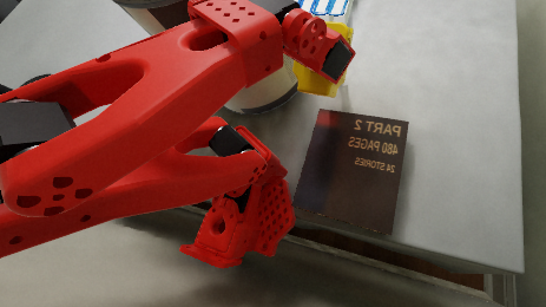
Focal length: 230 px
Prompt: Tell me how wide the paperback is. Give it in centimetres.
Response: 11 centimeters

